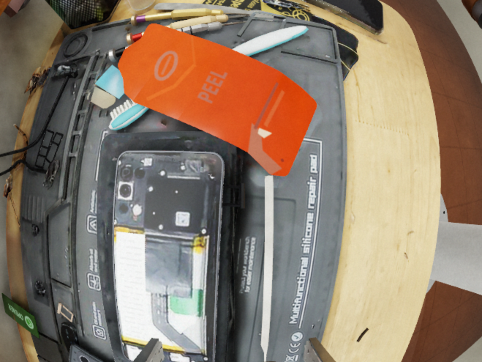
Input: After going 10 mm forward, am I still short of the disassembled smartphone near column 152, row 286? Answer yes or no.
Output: yes
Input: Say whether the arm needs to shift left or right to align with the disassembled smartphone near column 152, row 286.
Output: left
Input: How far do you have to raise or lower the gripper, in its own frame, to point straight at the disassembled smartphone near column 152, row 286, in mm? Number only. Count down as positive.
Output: -32
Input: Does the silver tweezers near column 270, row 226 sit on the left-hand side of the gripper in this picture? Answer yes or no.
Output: no
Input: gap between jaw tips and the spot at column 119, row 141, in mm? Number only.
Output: 162
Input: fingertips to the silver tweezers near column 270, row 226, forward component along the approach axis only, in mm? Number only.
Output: 42
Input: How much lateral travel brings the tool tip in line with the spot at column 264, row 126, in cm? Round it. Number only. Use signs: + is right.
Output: +2
